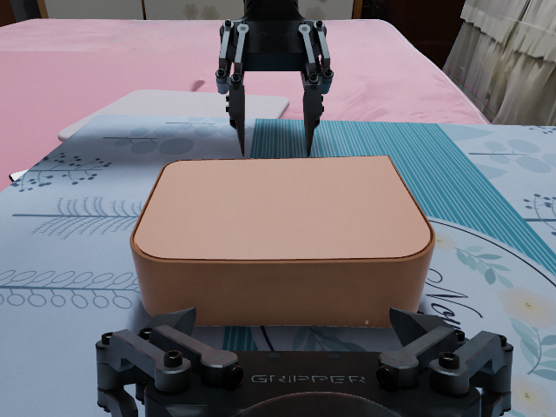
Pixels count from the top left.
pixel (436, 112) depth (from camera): 93.3 cm
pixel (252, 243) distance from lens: 22.7 cm
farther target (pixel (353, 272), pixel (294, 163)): pixel (294, 163)
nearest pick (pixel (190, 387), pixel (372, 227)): pixel (190, 387)
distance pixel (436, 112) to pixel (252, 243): 83.1 cm
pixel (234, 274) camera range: 21.7 cm
